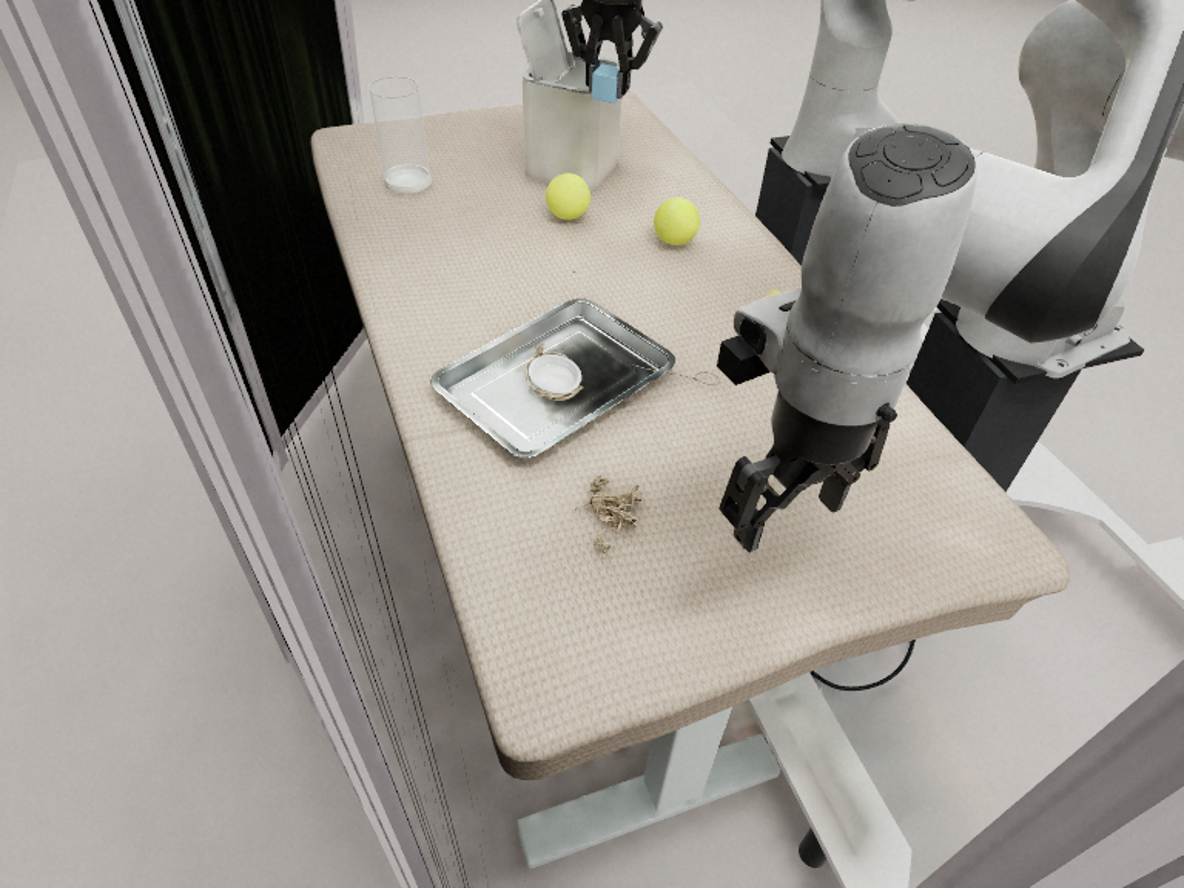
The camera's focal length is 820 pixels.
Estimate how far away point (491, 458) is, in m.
0.901
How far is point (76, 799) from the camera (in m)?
1.277
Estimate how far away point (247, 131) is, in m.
1.422
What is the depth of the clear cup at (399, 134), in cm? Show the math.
Actual size ≈ 7.0 cm
Opposite edges: (377, 138), (423, 131)
Size in the image = √((423 - 377)² + (138 - 131)²) = 47 px
Depth = focal length × actual size / size in the image = 820 × 7.0 / 47 = 122.1 cm
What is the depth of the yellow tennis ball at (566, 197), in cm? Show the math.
Actual size ≈ 6.6 cm
Opposite edges: (552, 212), (584, 180)
Size in the image = √((584 - 552)² + (212 - 180)²) = 45 px
Depth = focal length × actual size / size in the image = 820 × 6.6 / 45 = 120.3 cm
